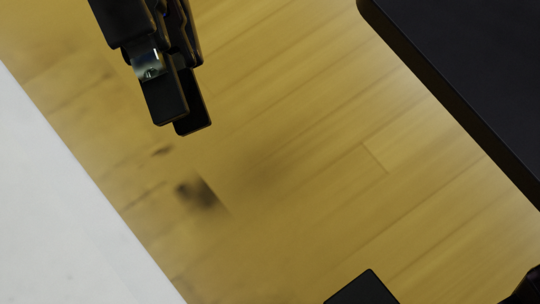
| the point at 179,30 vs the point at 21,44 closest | point at 179,30 |
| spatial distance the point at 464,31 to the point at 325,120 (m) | 0.95 |
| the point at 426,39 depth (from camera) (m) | 0.65 |
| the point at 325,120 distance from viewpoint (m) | 1.60 |
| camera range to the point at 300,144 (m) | 1.58 |
